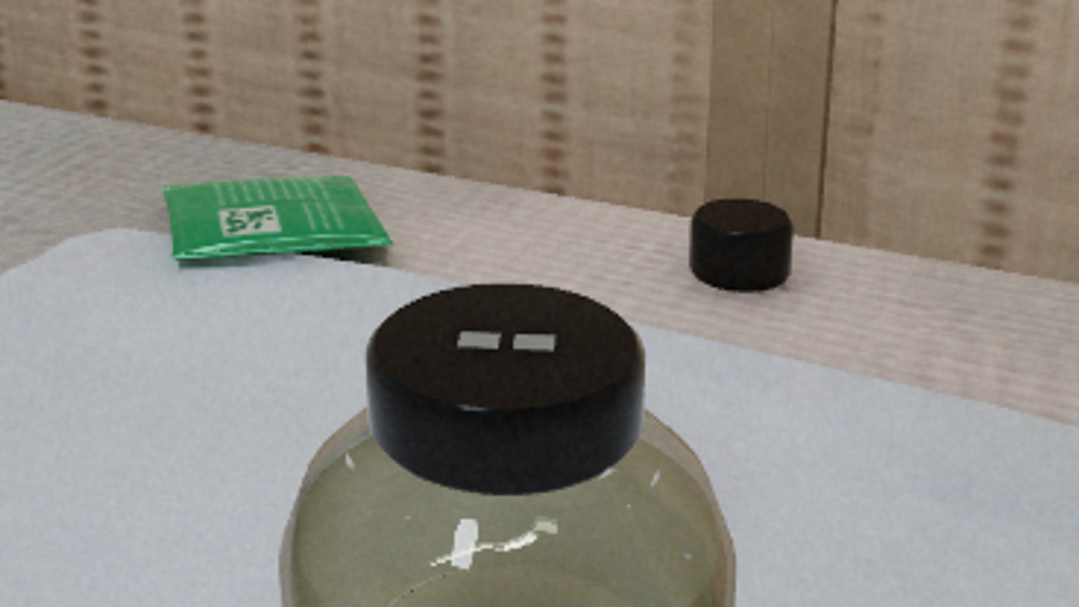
For this image, determine the depth of the black cap at pixel x=746, y=233. (in centimetres) Answer: 47.4cm
Before I pick it up, is the black cap at pixel x=746, y=233 wider than 5cm? (yes/no) Answer: no
How far is the green packet at pixel x=218, y=227 located from the black cap at pixel x=746, y=233, in centimetres? Answer: 19.1cm
